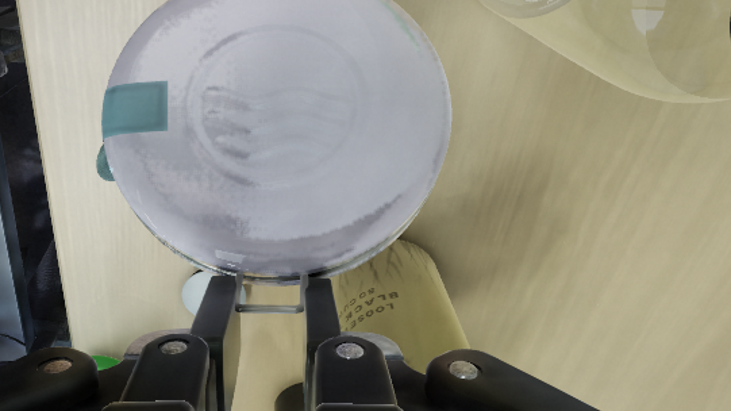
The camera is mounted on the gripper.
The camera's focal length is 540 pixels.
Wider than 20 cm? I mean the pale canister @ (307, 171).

No.

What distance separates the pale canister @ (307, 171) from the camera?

~13.4 cm.

